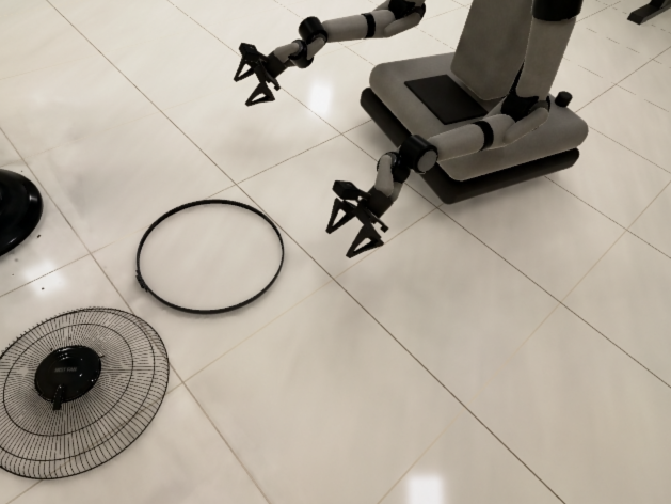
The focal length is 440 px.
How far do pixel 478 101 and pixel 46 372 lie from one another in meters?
1.18

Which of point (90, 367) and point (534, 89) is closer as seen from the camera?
point (90, 367)

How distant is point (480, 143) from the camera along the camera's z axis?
0.94 meters

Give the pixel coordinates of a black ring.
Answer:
(149, 229)

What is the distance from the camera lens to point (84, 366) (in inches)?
30.49

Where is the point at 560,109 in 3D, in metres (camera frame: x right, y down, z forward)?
(0.631, -0.399, 1.242)

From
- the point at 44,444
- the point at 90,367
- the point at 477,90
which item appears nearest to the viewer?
the point at 44,444

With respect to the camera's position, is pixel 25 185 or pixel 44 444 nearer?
pixel 44 444

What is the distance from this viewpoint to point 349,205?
96.9 centimetres

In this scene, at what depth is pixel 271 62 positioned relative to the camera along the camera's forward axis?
116.5cm

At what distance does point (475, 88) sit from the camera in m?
1.16

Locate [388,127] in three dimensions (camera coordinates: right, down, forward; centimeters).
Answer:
(15.4, -35.8, 127.5)

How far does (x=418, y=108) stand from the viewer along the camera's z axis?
117.0 cm

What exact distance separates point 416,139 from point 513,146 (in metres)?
0.36

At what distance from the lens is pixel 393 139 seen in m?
1.27

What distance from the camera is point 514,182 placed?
121.6 cm

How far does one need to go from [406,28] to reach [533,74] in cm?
43.9

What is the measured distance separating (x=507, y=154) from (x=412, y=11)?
46.7cm
